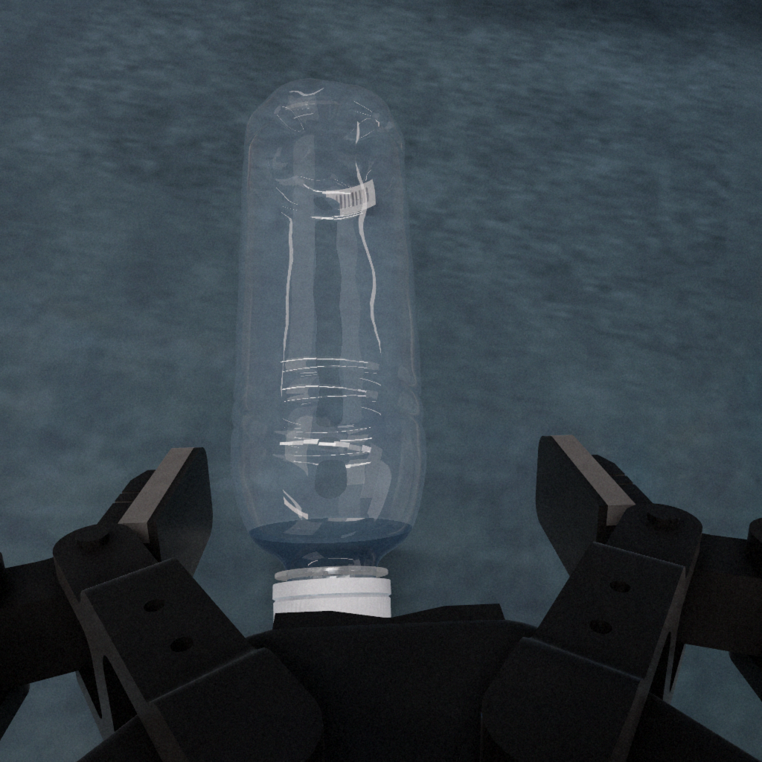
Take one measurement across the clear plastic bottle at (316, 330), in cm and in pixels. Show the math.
Real size: about 5.2 cm
Edge pixels: (236, 330), (418, 330)
Size in the image = 418 - 236 = 182 px
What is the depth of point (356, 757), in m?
0.064
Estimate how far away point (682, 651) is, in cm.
10.4
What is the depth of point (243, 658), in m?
0.066
